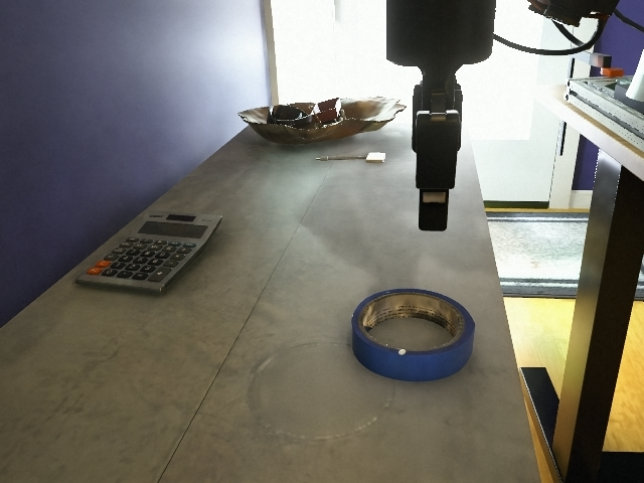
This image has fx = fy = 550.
Could you work out the distance between the grey calculator at [146, 253] and the black curved eyewear at [282, 112]? Answer in a sentence.
=> The Euclidean distance from the grey calculator at [146, 253] to the black curved eyewear at [282, 112] measures 520 mm.
Kindly provide the distance between the wooden tray at [367, 117] and the white rectangular block at [380, 156]. Answer in a sentence.
=> Measured point to point, the wooden tray at [367, 117] and the white rectangular block at [380, 156] are 185 mm apart.
Distance, the spot at [311, 342] to the blue masking tape at [430, 301]? Answer in a sentence.
=> As the crow flies, the spot at [311, 342] to the blue masking tape at [430, 301] is 105 mm.
I'd like to know the distance between the spot at [238, 389] and the spot at [473, 192]. Answer in a sentence.
=> A string stretched from the spot at [238, 389] to the spot at [473, 192] would measure 458 mm.
Which of the black curved eyewear at [282, 112] or the spot at [275, 251] is the shorter distance from the camera? Answer in a sentence.
=> In the depth comparison of the black curved eyewear at [282, 112] and the spot at [275, 251], the closer one is the spot at [275, 251].
Along the viewing direction, how far away is the white rectangular block at [380, 156]? Answer in a sentence.
=> The camera sees the white rectangular block at [380, 156] at a depth of 877 mm.
